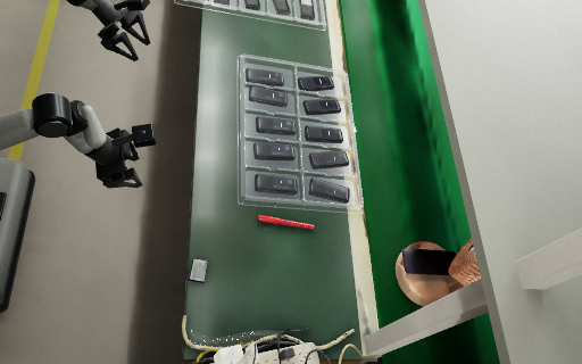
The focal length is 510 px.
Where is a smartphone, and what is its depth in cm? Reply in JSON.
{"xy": [429, 259], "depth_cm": 123.8}
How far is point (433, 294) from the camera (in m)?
1.210
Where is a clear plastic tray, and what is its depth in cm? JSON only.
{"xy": [285, 168], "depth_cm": 128.0}
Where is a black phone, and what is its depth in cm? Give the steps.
Pixel: (282, 100)
Opposite edges: (249, 93), (287, 100)
Span in pixels = √((287 − 249)² + (100 − 93)²) = 39 px
True span ≈ 10.7 cm
Distance = focal length × true span / span in pixels = 510 × 10.7 / 39 = 139.9 cm
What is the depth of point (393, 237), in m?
1.304
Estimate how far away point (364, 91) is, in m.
1.517
